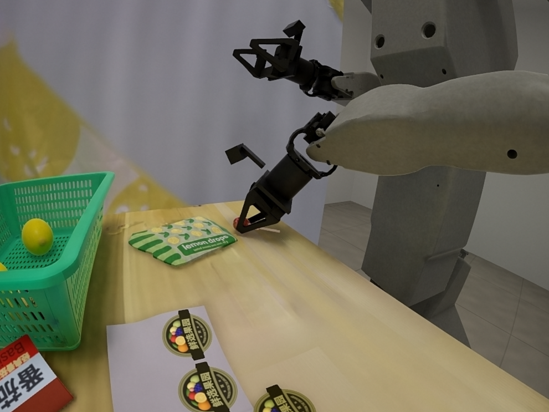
Prompt: Please compare the green plastic basket at pixel (67, 295) and the green candy bag at pixel (173, 243) and say which is nearer to the camera.
Response: The green plastic basket

Prompt: Tell me the distance between the spot at pixel (375, 37) and the spot at pixel (451, 206).
Response: 34.1 cm

Prompt: Depth of the spot at pixel (375, 37) from the viewer?
Response: 38.3 cm

Prompt: The yellow lemon at pixel (37, 237): more than 50 cm from the lens or not?
Response: No

Prompt: Judging by depth only, is the spot at pixel (456, 52) nearer to the viewer than the spot at pixel (157, 349)?
Response: No

